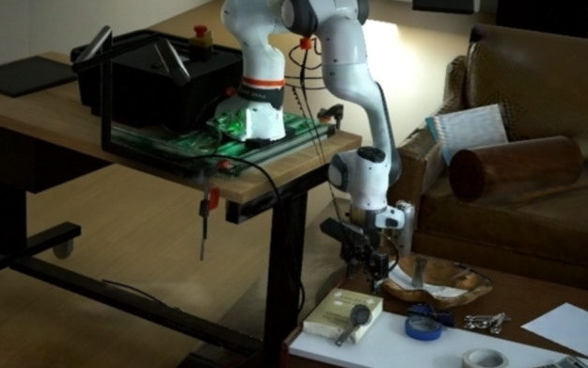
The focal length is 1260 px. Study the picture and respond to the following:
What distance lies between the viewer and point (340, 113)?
3.663 m

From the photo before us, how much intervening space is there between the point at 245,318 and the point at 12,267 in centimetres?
78.2

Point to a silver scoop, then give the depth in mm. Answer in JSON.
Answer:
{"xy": [358, 311], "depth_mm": 3111}

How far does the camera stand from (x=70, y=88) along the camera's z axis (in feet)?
12.612

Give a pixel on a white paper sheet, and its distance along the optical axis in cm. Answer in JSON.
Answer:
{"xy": [568, 331], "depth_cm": 320.9}

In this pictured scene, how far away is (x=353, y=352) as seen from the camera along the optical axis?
9.981 feet

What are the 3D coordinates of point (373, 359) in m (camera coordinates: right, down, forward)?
(0.192, 0.421, 3.018)

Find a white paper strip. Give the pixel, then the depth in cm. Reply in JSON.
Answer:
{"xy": [441, 289], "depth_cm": 337.0}

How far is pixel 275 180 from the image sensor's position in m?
3.274

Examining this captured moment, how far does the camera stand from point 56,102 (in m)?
3.705

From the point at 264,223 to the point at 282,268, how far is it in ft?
4.456

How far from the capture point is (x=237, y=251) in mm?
4560

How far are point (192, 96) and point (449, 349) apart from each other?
3.179ft

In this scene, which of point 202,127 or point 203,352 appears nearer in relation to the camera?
point 202,127

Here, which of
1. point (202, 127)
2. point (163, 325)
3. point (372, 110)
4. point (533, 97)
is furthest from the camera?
point (533, 97)

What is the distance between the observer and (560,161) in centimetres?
409.2

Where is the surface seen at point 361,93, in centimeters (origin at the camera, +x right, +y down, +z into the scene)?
(16.0, -21.3, 296.2)

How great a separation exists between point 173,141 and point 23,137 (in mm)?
569

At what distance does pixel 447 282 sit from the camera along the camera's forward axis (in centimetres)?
339.1

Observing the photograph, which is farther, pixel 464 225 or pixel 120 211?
pixel 120 211
